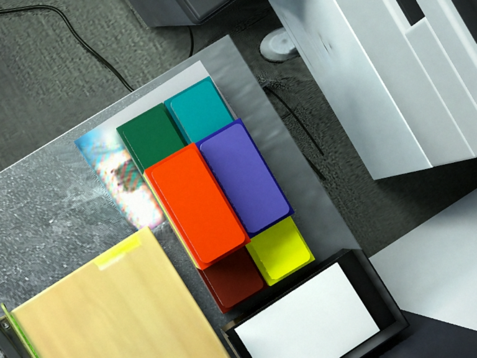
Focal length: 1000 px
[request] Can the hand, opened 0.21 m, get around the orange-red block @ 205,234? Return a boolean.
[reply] true
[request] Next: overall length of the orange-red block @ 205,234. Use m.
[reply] 0.19 m
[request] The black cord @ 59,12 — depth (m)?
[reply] 2.68 m
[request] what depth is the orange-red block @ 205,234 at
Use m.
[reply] 1.62 m
